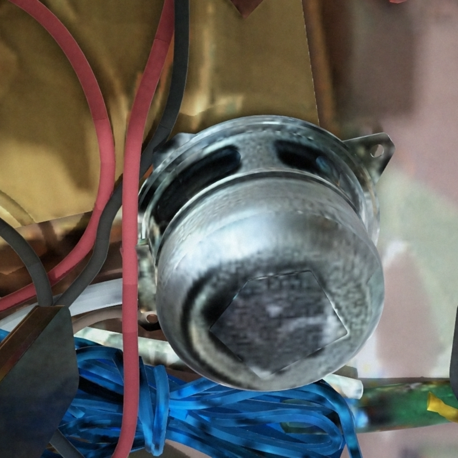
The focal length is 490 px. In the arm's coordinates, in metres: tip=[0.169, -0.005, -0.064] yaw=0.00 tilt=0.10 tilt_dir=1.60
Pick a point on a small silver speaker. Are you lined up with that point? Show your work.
Small silver speaker: at (236, 200)
Spot straight below the gripper: (263, 309)
Error right in the picture ~ -0.007 m
Error up in the picture ~ 0.027 m
Picture right, in the arm's axes = (cos(yaw), sin(yaw)) = (cos(0.00), sin(0.00)) = (1.000, 0.000)
Picture up, in the arm's axes = (-sin(yaw), cos(yaw)) = (0.000, 1.000)
Move = error right * picture right + error up * picture up = -0.007 * (1.000, 0.000) + 0.027 * (0.000, 1.000) = (-0.007, 0.027) m
Target = tip + move = (0.169, -0.005) + (-0.007, 0.027) = (0.162, 0.022) m
Distance to move = sqrt((-0.007)**2 + 0.027**2) = 0.028 m
Lined up (within 0.02 m)? 0.028 >= 0.02, so no
